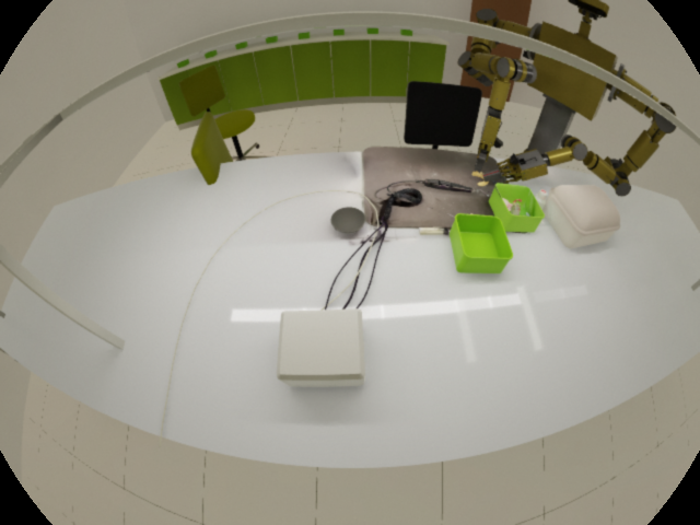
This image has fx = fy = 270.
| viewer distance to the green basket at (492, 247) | 656 mm. |
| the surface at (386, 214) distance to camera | 711 mm. |
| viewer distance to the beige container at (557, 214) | 666 mm. |
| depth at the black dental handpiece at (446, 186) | 768 mm. |
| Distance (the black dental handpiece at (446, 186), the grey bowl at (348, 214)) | 315 mm. |
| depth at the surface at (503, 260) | 567 mm. |
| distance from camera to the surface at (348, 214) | 727 mm. |
